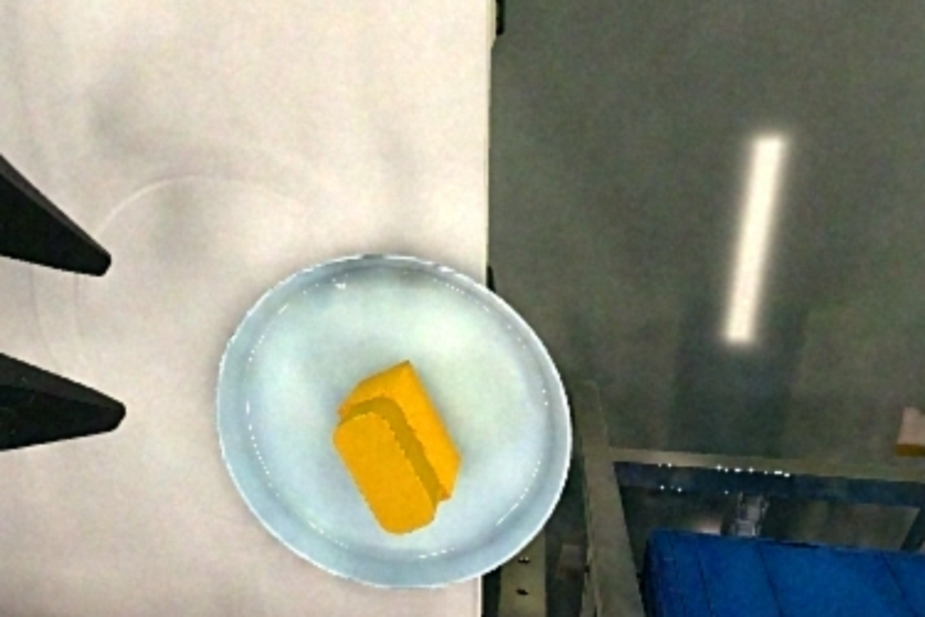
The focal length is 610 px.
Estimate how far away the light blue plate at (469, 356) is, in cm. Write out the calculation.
Real size ≈ 18.6 cm
Edge pixels: (265, 293), (520, 549)
Size in the image = sqrt((520 - 265)^2 + (549 - 293)^2) = 361 px
Depth = focal length * real size / size in the image = 610 * 18.6 / 361 = 31.4 cm
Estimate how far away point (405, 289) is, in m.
0.304
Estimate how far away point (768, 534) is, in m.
1.118
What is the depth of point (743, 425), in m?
1.064
